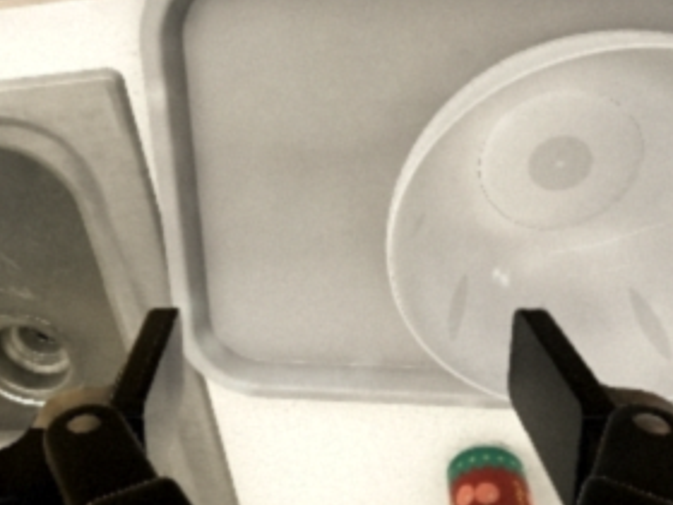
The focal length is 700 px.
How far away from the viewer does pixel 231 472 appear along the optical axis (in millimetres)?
567

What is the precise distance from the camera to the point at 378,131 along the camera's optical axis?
39.3 cm

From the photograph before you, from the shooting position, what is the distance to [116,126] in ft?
1.293

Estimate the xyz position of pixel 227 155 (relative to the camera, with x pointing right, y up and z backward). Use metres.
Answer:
(-0.066, 0.060, -0.404)

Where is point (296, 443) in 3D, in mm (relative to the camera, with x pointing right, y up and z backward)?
(-33, -138, -546)

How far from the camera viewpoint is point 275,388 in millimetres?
487

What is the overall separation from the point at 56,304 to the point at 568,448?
0.593 meters

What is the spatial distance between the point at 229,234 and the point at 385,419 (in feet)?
0.617

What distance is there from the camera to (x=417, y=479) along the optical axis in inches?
22.14

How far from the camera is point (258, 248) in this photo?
0.442m

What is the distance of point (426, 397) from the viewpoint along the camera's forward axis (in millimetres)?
486

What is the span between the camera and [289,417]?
53.0 centimetres

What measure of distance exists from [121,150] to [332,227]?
13.5 centimetres

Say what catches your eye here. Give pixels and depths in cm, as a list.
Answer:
- translucent plastic bowl (551, 188): 40.7 cm
